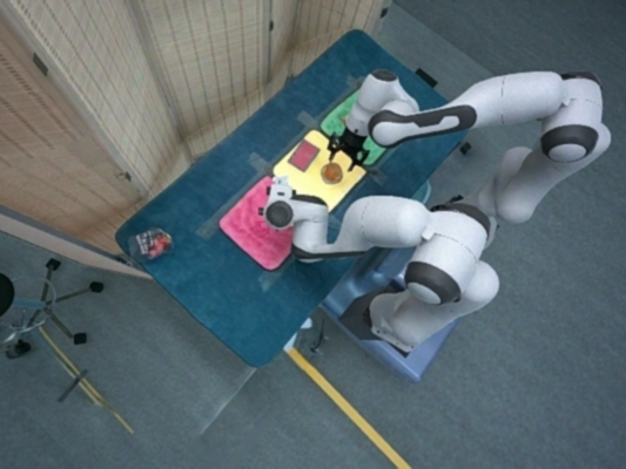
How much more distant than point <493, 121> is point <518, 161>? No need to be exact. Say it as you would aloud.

twenty-seven centimetres

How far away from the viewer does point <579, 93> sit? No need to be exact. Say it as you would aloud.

eighty centimetres

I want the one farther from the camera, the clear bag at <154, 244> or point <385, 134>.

the clear bag at <154, 244>

